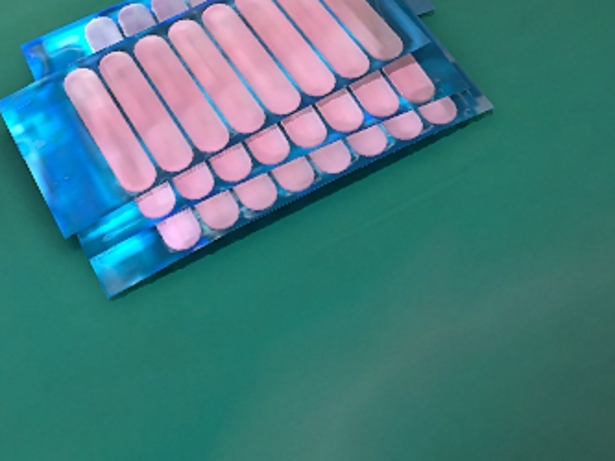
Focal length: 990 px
1. Taking depth into account, what's the distance between the spot at pixel (85, 161) and the spot at pixel (196, 222) in m? No need to be exact.
0.04 m.
2. Out of the spot at pixel (239, 200) and the spot at pixel (165, 2), which one is the farther away?
The spot at pixel (165, 2).
3. how far apart the spot at pixel (108, 58) and the spot at pixel (54, 135)
Report lengths in m. No need to be exact.
0.03 m.
